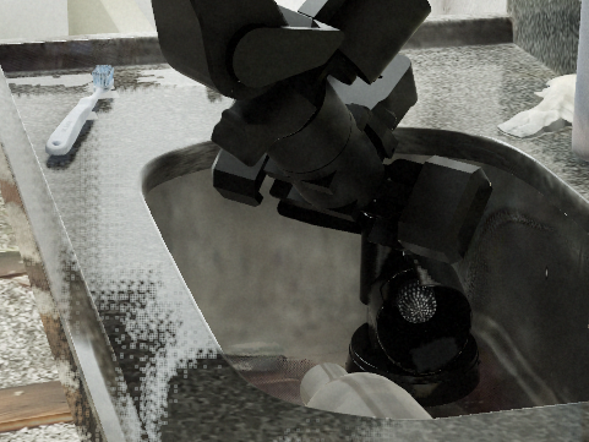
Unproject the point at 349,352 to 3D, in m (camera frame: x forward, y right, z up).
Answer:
(1.197, 0.039, -0.092)

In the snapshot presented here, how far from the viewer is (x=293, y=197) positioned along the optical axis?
3.611 feet

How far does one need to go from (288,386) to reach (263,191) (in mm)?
142

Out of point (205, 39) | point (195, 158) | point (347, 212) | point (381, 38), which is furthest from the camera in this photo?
point (195, 158)

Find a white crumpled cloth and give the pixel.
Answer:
(536, 119)

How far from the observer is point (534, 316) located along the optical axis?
1.208 meters

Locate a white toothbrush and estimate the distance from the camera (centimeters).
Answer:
(103, 72), 129.0 centimeters

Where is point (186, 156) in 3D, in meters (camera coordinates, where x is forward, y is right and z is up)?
(1.180, -0.075, 0.045)

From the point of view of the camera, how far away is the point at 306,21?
3.257 ft

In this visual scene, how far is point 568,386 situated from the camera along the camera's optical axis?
1148mm

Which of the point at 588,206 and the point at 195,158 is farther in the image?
the point at 195,158

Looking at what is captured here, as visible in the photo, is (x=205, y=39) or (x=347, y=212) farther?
(x=347, y=212)

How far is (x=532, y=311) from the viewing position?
1.211 meters

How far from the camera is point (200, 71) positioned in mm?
966

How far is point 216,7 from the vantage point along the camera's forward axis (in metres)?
0.944

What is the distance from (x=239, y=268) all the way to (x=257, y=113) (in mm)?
269

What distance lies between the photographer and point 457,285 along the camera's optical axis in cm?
115.3

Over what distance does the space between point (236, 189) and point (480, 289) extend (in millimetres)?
226

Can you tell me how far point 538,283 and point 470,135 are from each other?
116 millimetres
